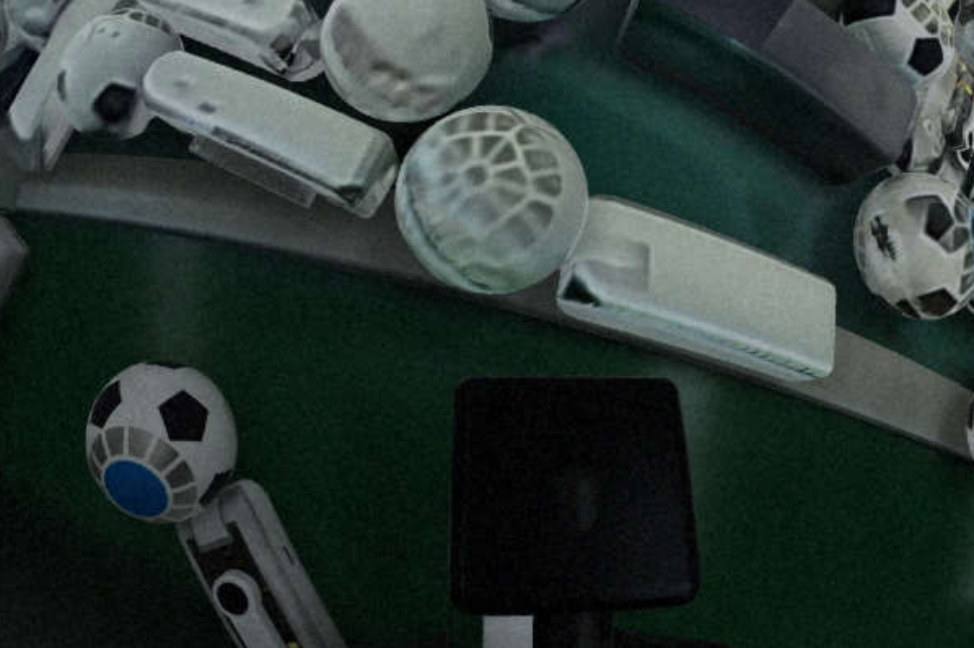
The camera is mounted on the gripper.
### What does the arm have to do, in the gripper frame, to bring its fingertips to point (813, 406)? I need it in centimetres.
Shift 12.9 cm right, 9.9 cm up and 0.7 cm forward.

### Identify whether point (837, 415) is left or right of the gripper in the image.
Right, judging by the image.

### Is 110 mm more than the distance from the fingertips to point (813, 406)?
No.

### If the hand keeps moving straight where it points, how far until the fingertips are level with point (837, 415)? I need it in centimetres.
0.7 cm or so.

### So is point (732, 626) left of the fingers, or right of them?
Right.

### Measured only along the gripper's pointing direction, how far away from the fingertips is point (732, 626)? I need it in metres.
0.015 m or so.

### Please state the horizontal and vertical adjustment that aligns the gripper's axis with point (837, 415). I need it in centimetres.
Move 14.4 cm right and 9.4 cm up.

